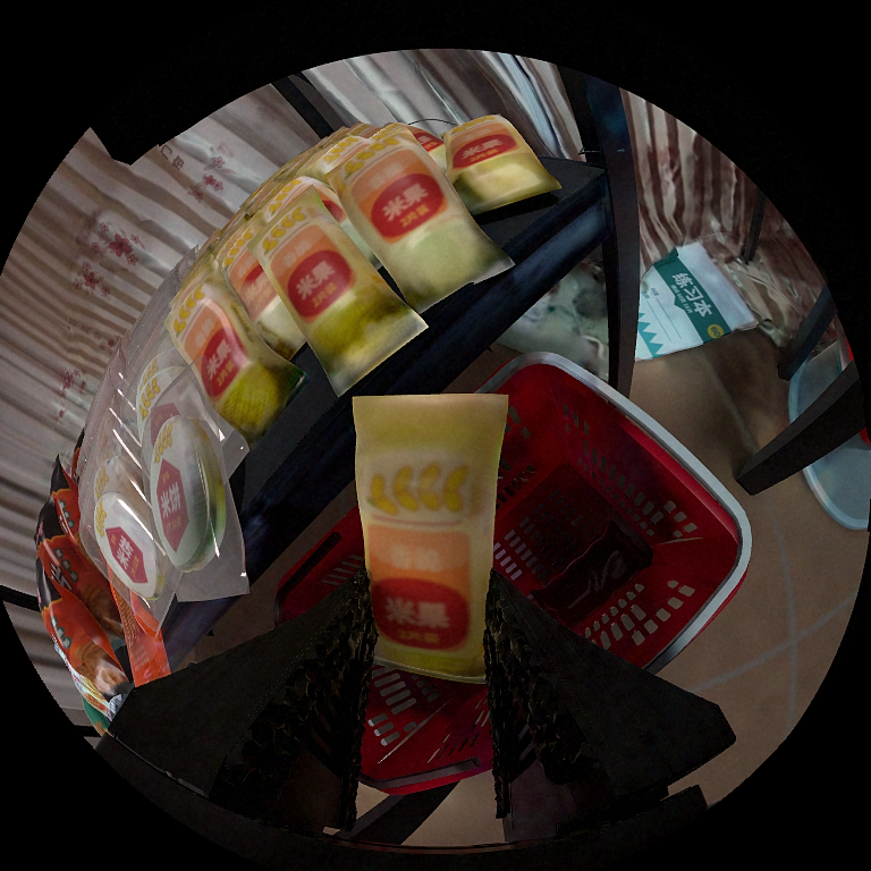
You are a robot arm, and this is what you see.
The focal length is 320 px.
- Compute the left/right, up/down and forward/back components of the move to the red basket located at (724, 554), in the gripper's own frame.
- right: 0.195 meters; down: 0.047 meters; forward: 0.040 meters
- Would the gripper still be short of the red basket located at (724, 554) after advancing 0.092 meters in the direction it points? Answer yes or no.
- no
